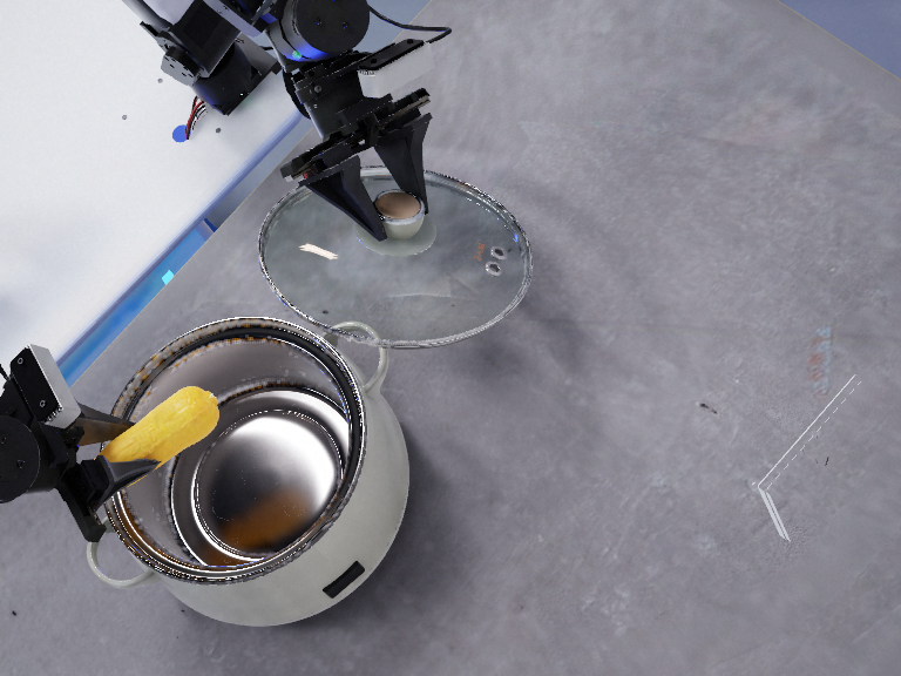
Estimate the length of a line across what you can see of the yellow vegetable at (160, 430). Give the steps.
Physical span: about 4.1 cm
Opposite edges: (147, 413), (177, 453)
Span in the image = sqrt((177 - 147)^2 + (453 - 413)^2) = 50 px
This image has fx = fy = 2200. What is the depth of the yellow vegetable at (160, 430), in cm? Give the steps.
Depth = focal length * physical span / span in the image = 2200 * 4.1 / 50 = 180.4 cm
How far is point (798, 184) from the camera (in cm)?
192.5
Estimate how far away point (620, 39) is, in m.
2.037
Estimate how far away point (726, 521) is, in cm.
182.0
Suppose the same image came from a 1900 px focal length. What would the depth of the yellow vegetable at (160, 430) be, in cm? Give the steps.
Depth = focal length * physical span / span in the image = 1900 * 4.1 / 50 = 155.8 cm
